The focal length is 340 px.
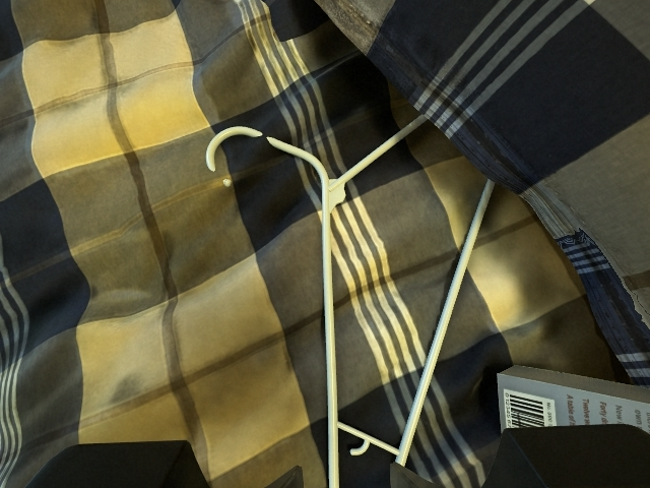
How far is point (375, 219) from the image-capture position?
0.908 ft

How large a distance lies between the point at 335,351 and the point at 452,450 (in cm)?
10.3

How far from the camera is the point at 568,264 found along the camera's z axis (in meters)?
0.269

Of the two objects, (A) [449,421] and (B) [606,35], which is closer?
(B) [606,35]

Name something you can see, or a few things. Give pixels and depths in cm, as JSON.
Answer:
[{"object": "white hanger", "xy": [336, 195], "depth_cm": 27.7}]

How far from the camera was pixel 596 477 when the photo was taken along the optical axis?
0.040m

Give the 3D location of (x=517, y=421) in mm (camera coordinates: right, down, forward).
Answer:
(126, 116, 220)

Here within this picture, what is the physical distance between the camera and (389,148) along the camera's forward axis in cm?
29.9

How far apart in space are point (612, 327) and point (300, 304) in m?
0.199

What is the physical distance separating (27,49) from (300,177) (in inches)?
11.55

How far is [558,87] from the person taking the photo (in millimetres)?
180

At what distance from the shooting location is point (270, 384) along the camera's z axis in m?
0.246

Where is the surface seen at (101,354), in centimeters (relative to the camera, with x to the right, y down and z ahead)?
(-16.7, 8.2, 25.0)

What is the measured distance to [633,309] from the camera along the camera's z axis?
7.52 inches

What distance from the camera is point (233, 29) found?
315 mm

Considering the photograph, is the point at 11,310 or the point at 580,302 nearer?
the point at 580,302

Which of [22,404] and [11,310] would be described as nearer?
[22,404]

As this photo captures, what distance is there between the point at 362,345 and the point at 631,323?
164 millimetres
